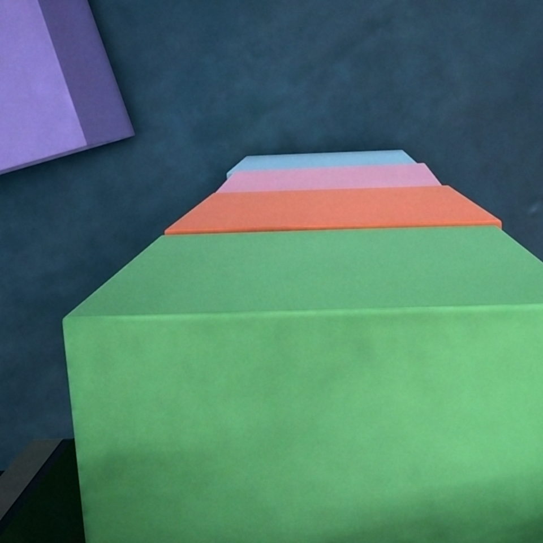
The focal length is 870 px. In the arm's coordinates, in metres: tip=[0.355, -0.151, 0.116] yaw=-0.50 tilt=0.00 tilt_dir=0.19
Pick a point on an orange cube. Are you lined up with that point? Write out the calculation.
Orange cube: at (264, 215)
Where the gripper would land: (341, 385)
Gap right in the picture ≈ -0.017 m
Gap up in the picture ≈ 0.035 m
Picture right, in the arm's axes = (cos(yaw), sin(yaw)) = (cos(-0.50), sin(-0.50)) = (0.878, -0.479)
Picture up, in the arm's axes = (-sin(yaw), cos(yaw)) = (0.479, 0.878)
Move = gap right × picture right + gap up × picture up = -0.017 × (0.878, -0.479) + 0.035 × (0.479, 0.878) = (0.002, 0.039) m
New position = tip + move = (0.355, -0.151) + (0.002, 0.039) = (0.357, -0.112) m
Distance to move = √(0.002² + 0.039²) = 0.039 m
Lined up (within 0.02 m)? 0.039 ≥ 0.02, so no
